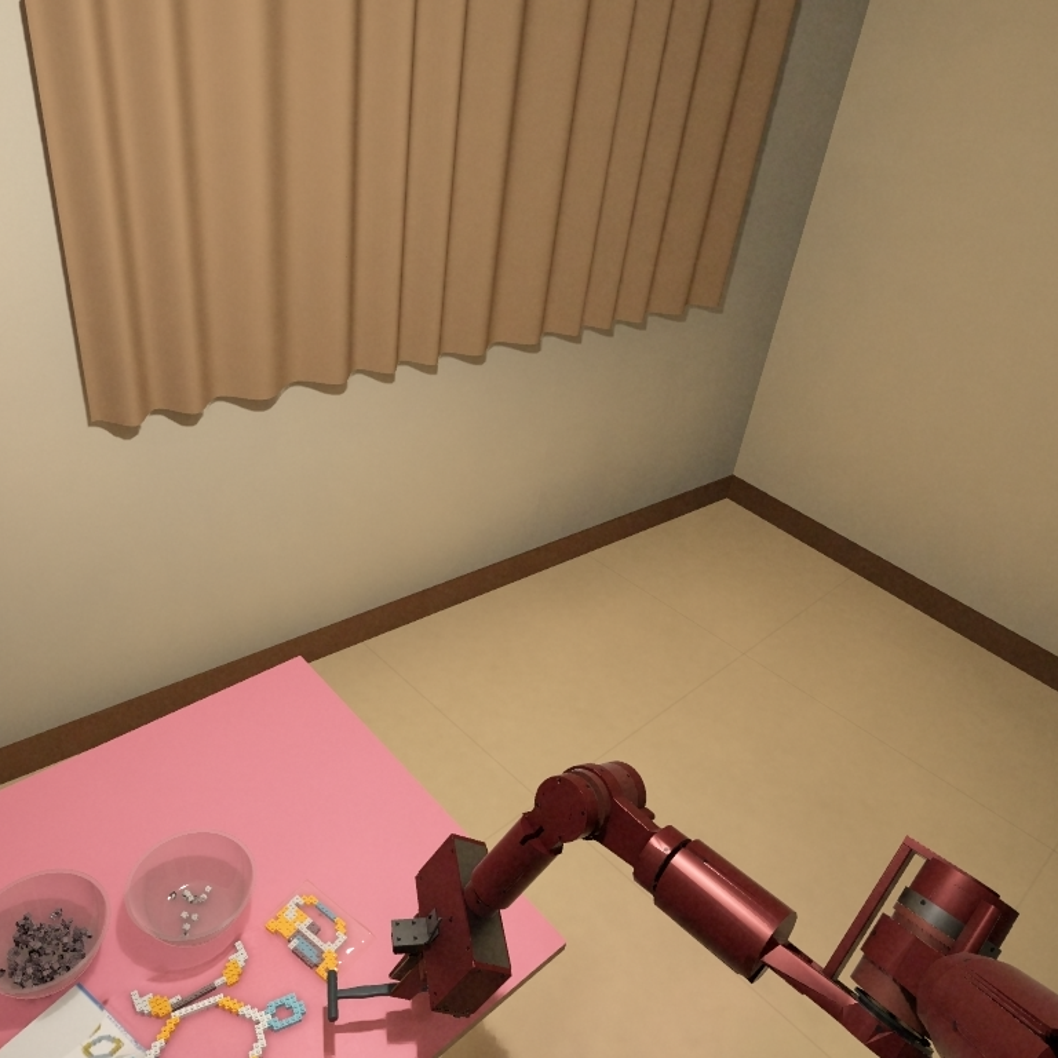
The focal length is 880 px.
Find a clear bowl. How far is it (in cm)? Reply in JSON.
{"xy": [186, 852], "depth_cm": 103.5}
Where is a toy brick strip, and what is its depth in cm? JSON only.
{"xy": [233, 963], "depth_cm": 95.8}
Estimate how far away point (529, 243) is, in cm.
192.5
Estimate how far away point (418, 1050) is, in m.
0.908
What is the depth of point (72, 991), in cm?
92.4
